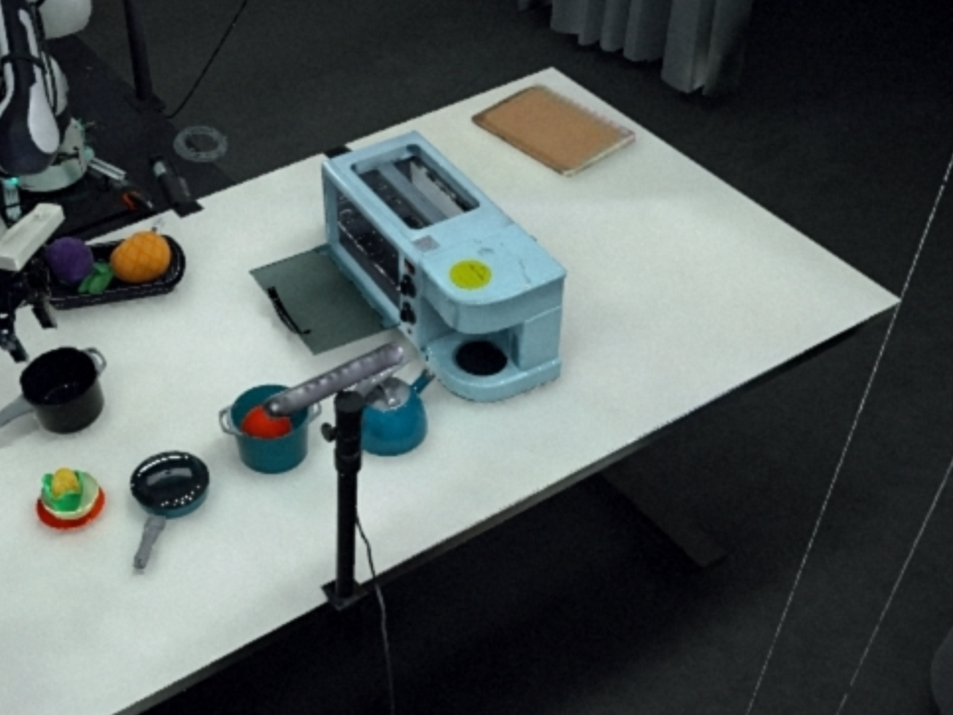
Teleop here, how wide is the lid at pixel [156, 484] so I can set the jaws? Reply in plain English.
For the lid at pixel [156, 484], the width is 0.11 meters.
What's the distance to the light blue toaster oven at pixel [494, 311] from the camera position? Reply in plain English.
The light blue toaster oven at pixel [494, 311] appears at a camera distance of 1.94 meters.
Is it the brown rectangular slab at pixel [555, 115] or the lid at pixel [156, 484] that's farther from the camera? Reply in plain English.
Ranking the brown rectangular slab at pixel [555, 115] and the lid at pixel [156, 484] by depth, the farther comes out as the brown rectangular slab.
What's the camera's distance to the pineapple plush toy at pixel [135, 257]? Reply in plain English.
The depth of the pineapple plush toy at pixel [135, 257] is 2.24 meters.
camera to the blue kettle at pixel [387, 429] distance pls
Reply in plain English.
Looking through the camera, the blue kettle at pixel [387, 429] is about 1.95 meters away.
